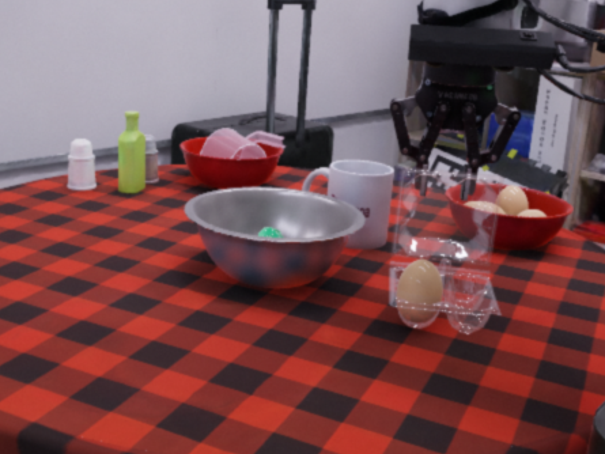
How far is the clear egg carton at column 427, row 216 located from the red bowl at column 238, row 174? 40.3 cm
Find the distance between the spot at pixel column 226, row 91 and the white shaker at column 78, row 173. 132.3 cm
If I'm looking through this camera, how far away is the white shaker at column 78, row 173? 118.1 cm
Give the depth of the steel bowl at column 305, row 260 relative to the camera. 83.7 cm
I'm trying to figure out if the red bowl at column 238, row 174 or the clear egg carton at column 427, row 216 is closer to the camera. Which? the clear egg carton
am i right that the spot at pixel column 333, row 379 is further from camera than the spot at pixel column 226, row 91 nope
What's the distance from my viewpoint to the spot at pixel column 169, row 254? 95.6 cm
